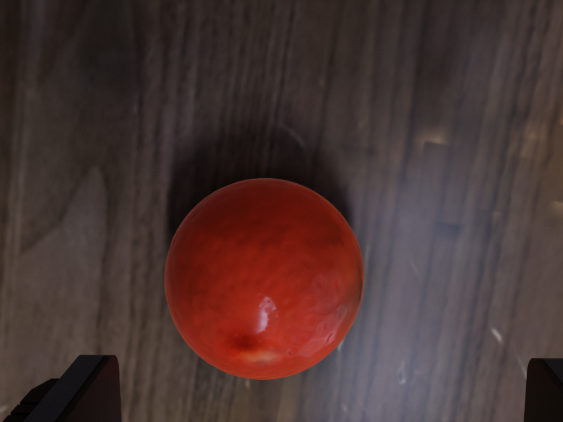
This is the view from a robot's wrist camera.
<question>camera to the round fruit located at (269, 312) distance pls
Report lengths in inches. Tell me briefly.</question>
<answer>7.1 inches.</answer>
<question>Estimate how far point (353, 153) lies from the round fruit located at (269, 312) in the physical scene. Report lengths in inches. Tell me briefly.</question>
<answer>It's about 2.9 inches.</answer>
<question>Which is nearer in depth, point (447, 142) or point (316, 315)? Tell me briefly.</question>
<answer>Looks like point (316, 315).</answer>
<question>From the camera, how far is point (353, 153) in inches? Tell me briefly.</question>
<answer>About 9.2 inches.</answer>
